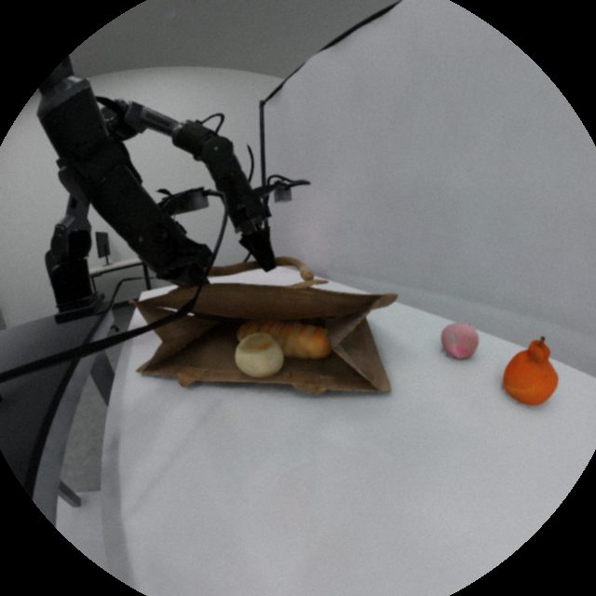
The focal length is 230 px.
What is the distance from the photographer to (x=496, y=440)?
0.147 m

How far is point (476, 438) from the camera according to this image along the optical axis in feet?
0.528

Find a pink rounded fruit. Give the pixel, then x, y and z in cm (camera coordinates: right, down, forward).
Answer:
(465, 341), at (25.8, 6.7, 28.7)

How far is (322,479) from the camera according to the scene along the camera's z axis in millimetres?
158

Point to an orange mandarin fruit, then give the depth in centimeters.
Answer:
(534,369), 16.9 centimeters

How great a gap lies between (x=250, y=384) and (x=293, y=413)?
3.25 inches

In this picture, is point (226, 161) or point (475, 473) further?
point (226, 161)

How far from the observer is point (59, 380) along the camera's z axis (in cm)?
14.8

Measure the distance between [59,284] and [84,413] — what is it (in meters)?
1.342

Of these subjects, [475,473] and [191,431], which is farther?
[191,431]

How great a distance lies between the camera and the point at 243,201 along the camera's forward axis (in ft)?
1.110

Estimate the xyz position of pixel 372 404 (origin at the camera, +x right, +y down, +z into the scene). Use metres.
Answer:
(0.089, 0.127, 0.244)

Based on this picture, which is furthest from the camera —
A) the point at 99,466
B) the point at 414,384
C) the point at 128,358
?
the point at 99,466

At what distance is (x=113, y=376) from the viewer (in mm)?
344

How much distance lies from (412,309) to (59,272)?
812mm

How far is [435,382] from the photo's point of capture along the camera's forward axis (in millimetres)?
263

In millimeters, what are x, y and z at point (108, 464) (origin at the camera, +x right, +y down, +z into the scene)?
(-200, 176, 137)

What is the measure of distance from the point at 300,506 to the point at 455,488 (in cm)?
13.7

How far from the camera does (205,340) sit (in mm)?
398
